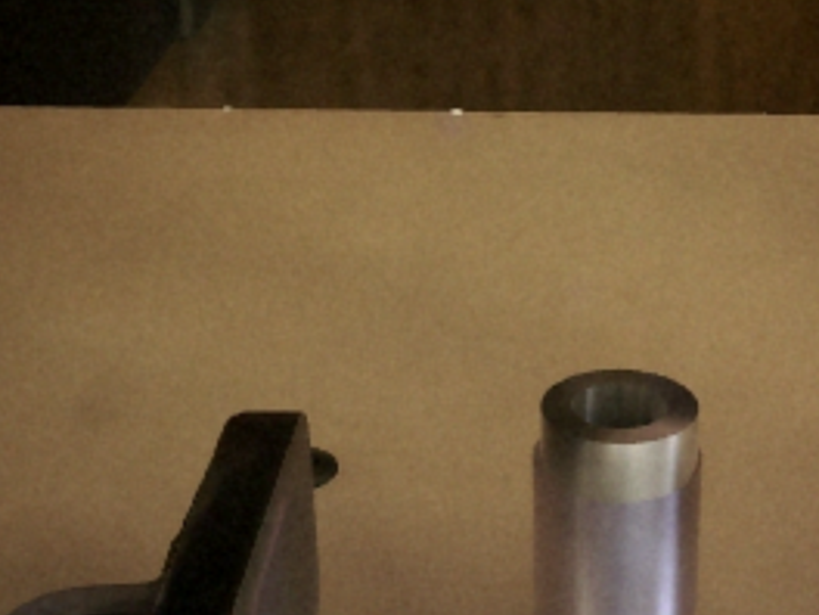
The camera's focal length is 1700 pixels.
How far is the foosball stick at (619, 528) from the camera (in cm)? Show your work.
Actual size ≈ 1.5 cm
Edge pixels: (534, 528), (701, 528)
Apparent size = 701 − 534 = 167 px
Depth = focal length × actual size ÷ apparent size = 1700 × 1.5 ÷ 167 = 15.3 cm
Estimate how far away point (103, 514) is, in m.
0.245
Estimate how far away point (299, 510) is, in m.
0.150
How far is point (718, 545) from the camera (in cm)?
23.8
